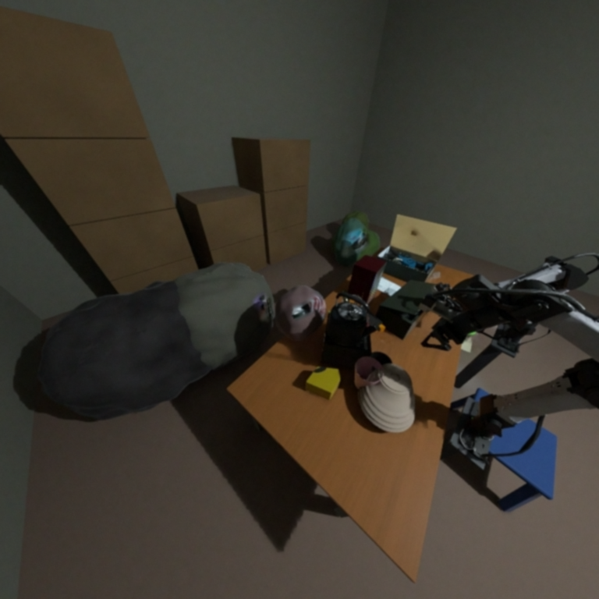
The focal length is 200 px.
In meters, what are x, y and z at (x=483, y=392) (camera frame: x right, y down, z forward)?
(0.948, 0.481, 1.011)

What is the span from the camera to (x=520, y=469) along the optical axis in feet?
2.556

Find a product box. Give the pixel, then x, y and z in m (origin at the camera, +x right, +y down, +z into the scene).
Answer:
[371,267], at (0.386, -0.169, 1.049)

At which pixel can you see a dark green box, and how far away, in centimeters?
(410, 292), 105.8 centimeters

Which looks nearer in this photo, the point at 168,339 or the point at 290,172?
the point at 168,339

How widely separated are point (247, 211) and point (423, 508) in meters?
2.123

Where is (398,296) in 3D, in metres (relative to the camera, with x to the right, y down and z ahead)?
(0.527, -0.014, 1.039)

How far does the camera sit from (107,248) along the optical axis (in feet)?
4.366

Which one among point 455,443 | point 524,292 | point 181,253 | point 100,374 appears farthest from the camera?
point 181,253

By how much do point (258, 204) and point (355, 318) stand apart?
5.463ft

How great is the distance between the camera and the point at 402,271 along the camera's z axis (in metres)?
1.360

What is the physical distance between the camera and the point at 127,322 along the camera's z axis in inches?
33.47

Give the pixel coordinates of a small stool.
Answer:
(543, 454)

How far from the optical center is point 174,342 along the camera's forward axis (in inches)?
37.48

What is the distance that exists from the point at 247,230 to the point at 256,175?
1.670 ft

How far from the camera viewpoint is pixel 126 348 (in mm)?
838

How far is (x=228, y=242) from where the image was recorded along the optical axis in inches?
74.82

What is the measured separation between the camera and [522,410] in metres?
0.538

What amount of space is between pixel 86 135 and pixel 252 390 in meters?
1.591

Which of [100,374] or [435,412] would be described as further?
[100,374]
